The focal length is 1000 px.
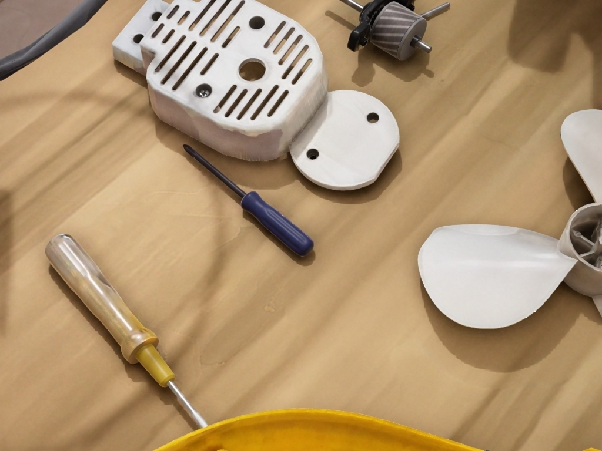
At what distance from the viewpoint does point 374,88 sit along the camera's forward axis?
1.696 feet

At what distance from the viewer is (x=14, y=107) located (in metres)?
0.506

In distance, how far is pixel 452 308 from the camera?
0.434 m

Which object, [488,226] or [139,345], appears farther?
[488,226]

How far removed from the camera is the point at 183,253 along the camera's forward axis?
0.464 m

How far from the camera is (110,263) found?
460 millimetres

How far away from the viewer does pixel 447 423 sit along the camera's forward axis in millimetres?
423

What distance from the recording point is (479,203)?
0.481 metres

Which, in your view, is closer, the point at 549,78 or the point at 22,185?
the point at 22,185

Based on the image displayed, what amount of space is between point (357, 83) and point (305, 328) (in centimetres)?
14.3

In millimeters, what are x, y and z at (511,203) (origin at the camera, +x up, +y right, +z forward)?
(11, 102, 481)

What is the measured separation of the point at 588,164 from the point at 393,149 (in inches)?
3.63

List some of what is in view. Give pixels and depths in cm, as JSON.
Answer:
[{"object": "white motor cover", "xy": [326, 121], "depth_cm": 49.0}, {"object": "blue screwdriver", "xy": [271, 217], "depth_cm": 46.3}, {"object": "white fan blade", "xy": [471, 270], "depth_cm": 44.9}, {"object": "rotor", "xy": [398, 34], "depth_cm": 50.8}]

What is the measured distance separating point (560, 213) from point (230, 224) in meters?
0.158

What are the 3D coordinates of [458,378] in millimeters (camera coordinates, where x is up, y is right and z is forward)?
(-67, 68, 434)

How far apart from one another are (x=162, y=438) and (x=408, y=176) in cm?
17.4

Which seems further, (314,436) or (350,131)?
(350,131)

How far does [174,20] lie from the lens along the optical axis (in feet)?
1.621
